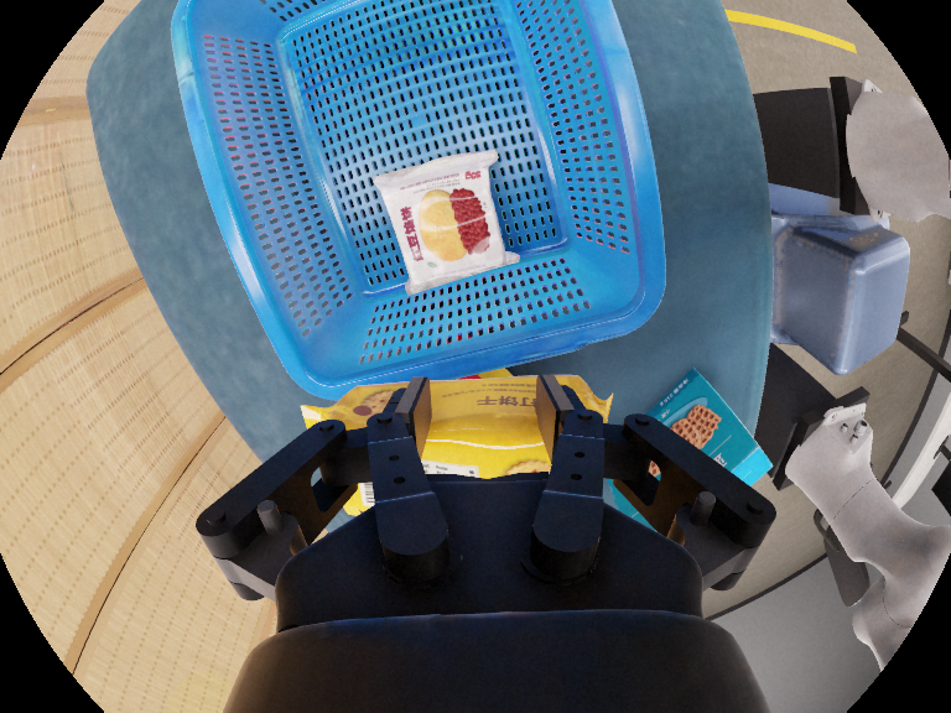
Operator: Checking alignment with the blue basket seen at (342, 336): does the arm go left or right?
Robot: Left
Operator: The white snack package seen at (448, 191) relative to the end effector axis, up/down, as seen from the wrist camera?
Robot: 10.6cm up
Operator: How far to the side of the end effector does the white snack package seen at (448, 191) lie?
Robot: 2.4cm left
